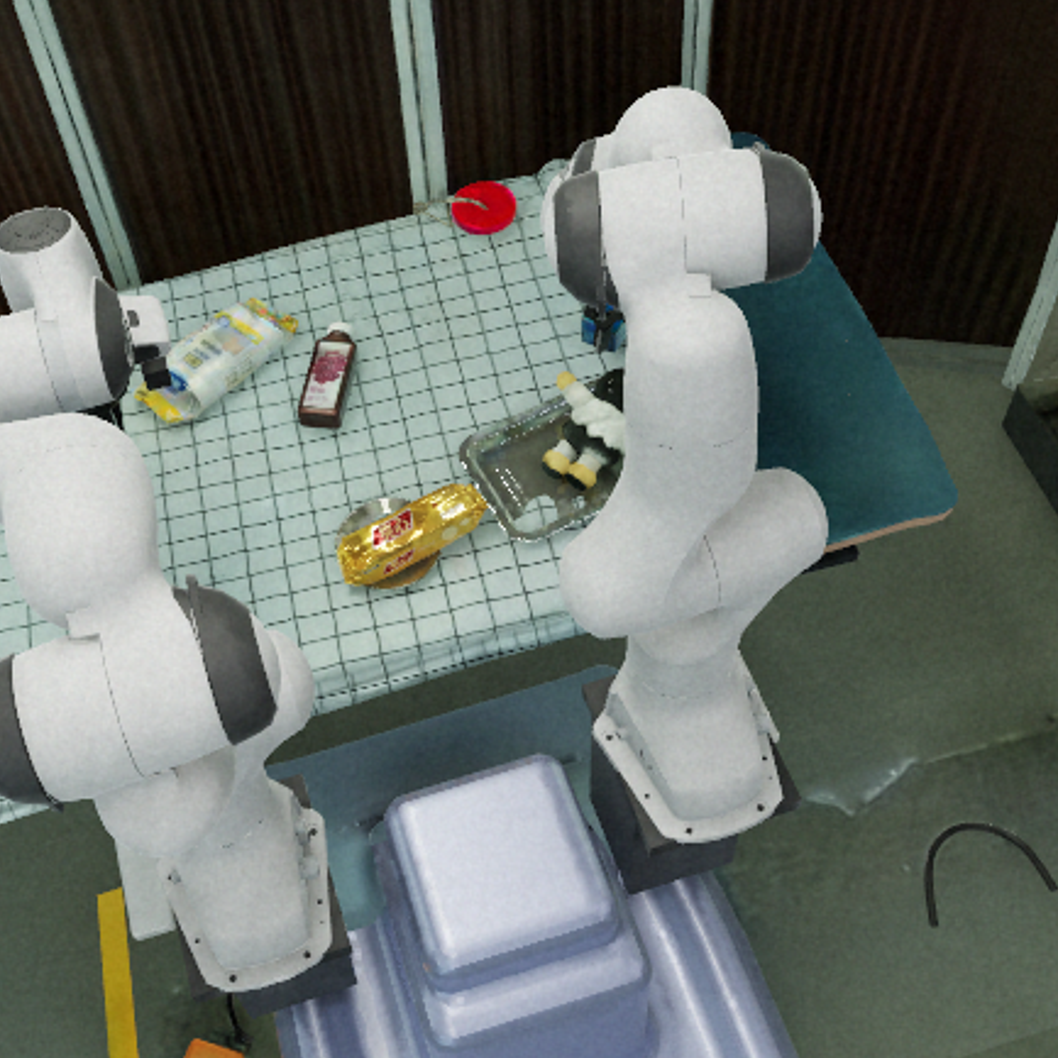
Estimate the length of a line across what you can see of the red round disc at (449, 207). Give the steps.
Physical size ≈ 14.7 cm
Edge pixels: (412, 207), (514, 207)
Size in the image = 514 − 412 = 102 px
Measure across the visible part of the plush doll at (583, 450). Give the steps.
Physical size ≈ 13.5 cm
Edge pixels: (583, 386), (583, 491)
Size in the image = 491 − 386 = 105 px
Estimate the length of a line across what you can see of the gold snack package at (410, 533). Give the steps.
Physical size ≈ 19.3 cm
Edge pixels: (339, 569), (483, 497)
Size in the image = √((483 − 339)² + (569 − 497)²) = 161 px
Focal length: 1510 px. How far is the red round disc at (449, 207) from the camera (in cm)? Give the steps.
Depth = focal length × physical size ÷ size in the image = 1510 × 14.7 ÷ 102 = 217.6 cm
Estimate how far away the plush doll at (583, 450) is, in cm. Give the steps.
Depth = focal length × physical size ÷ size in the image = 1510 × 13.5 ÷ 105 = 194.1 cm
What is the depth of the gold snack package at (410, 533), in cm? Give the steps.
Depth = focal length × physical size ÷ size in the image = 1510 × 19.3 ÷ 161 = 181.0 cm
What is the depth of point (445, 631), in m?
1.79
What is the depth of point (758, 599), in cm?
140.7
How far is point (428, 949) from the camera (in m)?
1.56
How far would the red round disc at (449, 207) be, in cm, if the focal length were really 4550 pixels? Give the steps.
Depth = focal length × physical size ÷ size in the image = 4550 × 14.7 ÷ 102 = 655.7 cm
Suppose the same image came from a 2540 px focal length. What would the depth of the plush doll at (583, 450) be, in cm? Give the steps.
Depth = focal length × physical size ÷ size in the image = 2540 × 13.5 ÷ 105 = 326.6 cm
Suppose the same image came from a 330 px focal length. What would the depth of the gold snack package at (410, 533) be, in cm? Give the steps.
Depth = focal length × physical size ÷ size in the image = 330 × 19.3 ÷ 161 = 39.6 cm
